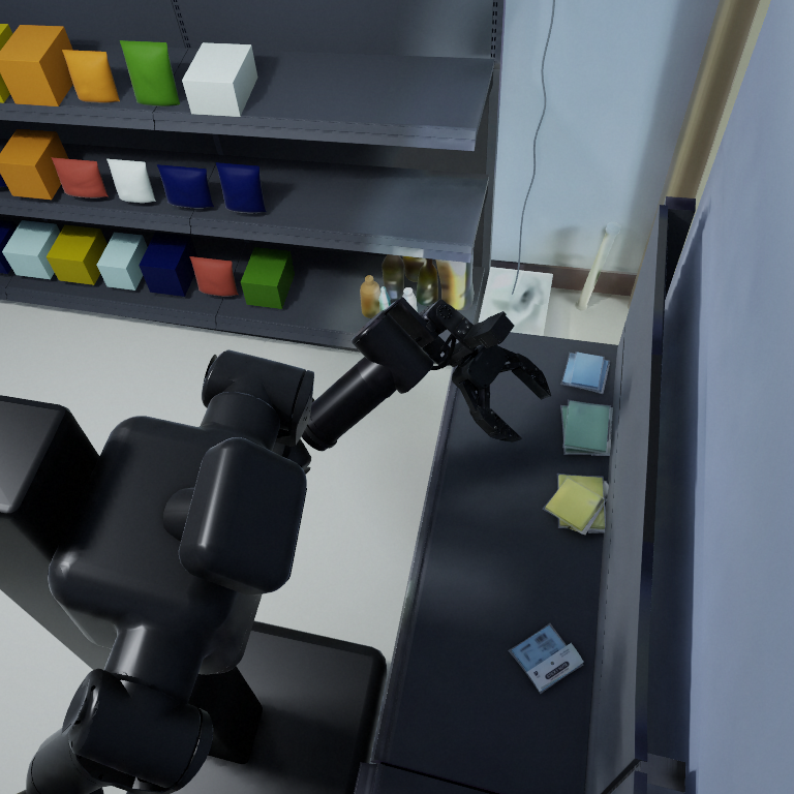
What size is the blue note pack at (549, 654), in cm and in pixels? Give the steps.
True size ≈ 8.4 cm
Edge pixels: (524, 671), (566, 644)
Size in pixels = √((566 − 524)² + (671 − 644)²) = 50 px
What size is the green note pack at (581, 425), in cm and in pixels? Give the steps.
True size ≈ 8.6 cm
Edge pixels: (565, 423), (611, 430)
Size in pixels = √((611 − 565)² + (430 − 423)²) = 47 px
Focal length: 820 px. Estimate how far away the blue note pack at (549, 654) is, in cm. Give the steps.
Distance = focal length × true size ÷ size in pixels = 820 × 8.4 ÷ 50 = 137.8 cm
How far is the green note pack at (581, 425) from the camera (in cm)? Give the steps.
Distance = focal length × true size ÷ size in pixels = 820 × 8.6 ÷ 47 = 150.0 cm
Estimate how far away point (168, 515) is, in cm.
92.8
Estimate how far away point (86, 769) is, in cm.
88.5
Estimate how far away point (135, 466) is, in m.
0.976
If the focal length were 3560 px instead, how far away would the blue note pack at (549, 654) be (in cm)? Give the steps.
Distance = focal length × true size ÷ size in pixels = 3560 × 8.4 ÷ 50 = 598.1 cm
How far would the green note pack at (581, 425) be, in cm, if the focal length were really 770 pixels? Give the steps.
Distance = focal length × true size ÷ size in pixels = 770 × 8.6 ÷ 47 = 140.9 cm
